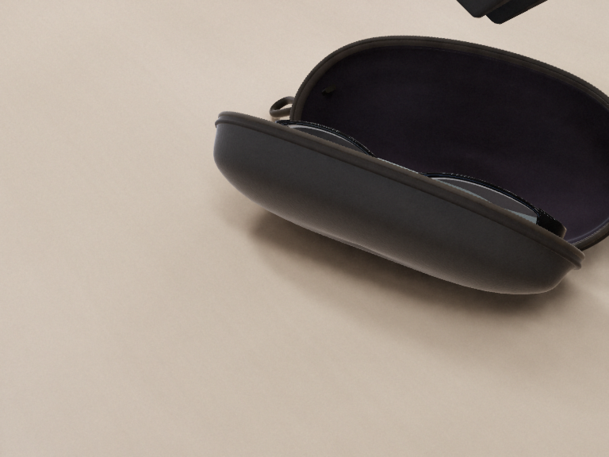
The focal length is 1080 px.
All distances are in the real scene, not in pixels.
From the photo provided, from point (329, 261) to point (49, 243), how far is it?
0.408ft

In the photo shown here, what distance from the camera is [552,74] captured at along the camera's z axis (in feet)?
1.418

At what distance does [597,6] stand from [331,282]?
323 mm

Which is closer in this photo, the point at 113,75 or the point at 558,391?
the point at 558,391

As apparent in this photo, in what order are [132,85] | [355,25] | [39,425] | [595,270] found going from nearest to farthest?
[39,425] → [595,270] → [132,85] → [355,25]

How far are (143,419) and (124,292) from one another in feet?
0.258

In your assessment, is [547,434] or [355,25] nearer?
[547,434]

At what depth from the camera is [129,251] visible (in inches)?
17.99

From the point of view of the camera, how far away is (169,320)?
412 mm

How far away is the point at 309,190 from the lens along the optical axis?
0.400 meters

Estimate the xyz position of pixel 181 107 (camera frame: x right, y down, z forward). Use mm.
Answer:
(-66, -65, 577)

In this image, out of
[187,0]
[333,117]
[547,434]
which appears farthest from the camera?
[187,0]

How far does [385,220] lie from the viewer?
381 mm

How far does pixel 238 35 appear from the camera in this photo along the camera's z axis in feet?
2.167

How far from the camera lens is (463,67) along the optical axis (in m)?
0.468

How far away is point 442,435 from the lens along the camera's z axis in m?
0.346

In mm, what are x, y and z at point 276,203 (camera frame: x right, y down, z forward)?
(-11, -10, 426)

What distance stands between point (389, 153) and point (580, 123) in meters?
0.092

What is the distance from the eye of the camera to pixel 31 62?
64.9cm

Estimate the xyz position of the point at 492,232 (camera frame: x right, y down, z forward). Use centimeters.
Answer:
(6.3, 0.1, 36.4)

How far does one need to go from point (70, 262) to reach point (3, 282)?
2.8 centimetres

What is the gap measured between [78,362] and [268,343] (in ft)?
0.229

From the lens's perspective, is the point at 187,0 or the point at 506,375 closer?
the point at 506,375
